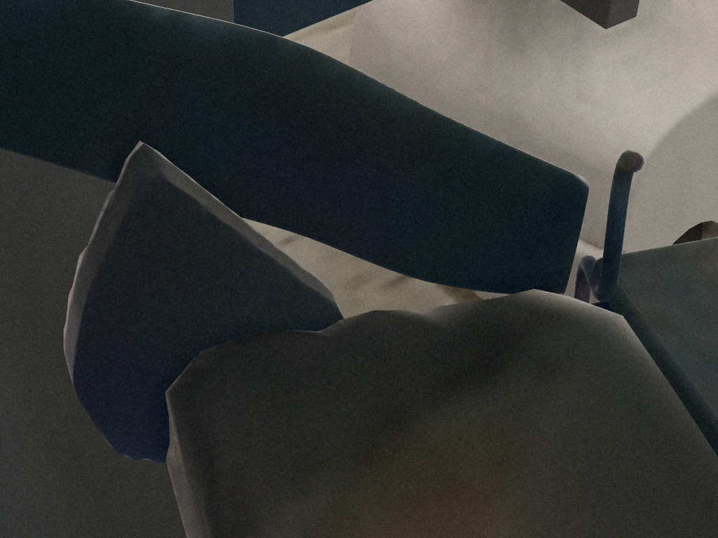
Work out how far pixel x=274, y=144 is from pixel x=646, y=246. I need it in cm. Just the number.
90.2
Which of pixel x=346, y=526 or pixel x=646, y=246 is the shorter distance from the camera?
pixel x=346, y=526
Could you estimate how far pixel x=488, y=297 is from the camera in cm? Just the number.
119.2
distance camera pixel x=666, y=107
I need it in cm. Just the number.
102.5
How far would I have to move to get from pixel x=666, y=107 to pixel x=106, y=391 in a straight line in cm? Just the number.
86.2
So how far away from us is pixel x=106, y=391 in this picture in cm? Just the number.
23.2
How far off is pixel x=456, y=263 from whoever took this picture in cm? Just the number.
26.6
